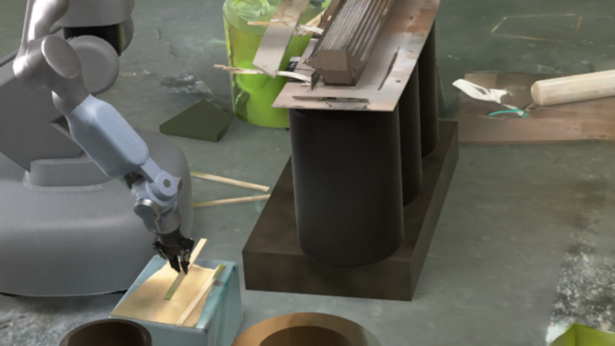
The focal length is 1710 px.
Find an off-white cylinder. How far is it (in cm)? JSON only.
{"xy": [583, 90], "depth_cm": 490.3}
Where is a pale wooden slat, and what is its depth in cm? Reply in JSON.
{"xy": [195, 302], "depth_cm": 382.5}
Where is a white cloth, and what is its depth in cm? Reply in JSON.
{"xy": [479, 94], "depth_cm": 499.1}
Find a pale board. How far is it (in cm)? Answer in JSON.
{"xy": [290, 14], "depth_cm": 421.6}
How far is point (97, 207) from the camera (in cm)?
404.6
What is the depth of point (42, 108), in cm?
404.7
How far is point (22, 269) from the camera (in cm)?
405.4
